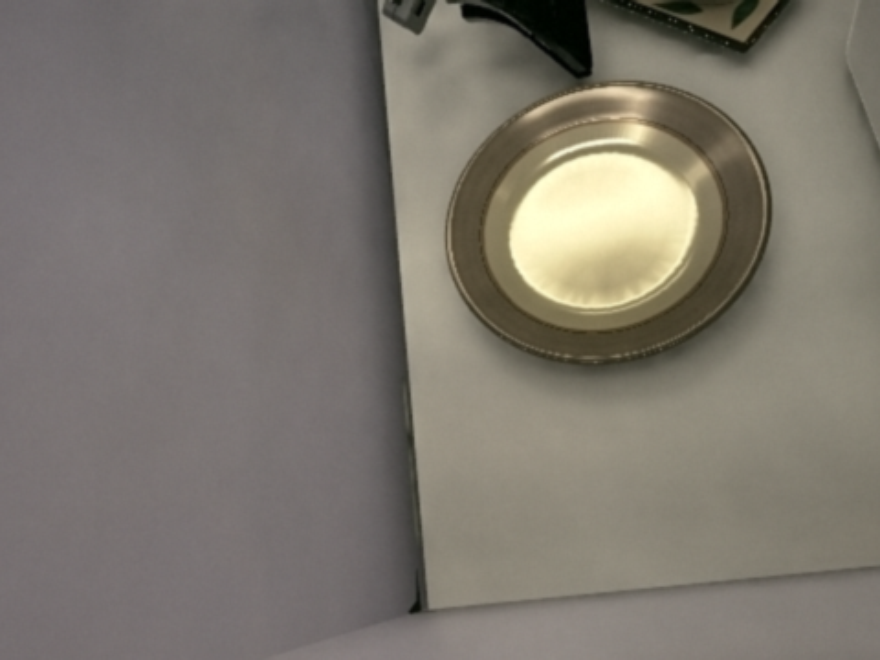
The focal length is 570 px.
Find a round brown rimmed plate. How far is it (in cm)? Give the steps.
Pixel: (649, 266)
Edges: (445, 222), (771, 222)
Apparent size = 771 - 445 = 326 px
True size ≈ 22.5 cm
Distance = focal length * true size / apparent size = 570 * 22.5 / 326 = 39.3 cm
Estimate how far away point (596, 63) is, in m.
0.483
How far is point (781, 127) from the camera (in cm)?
41.5
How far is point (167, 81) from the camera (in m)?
0.290
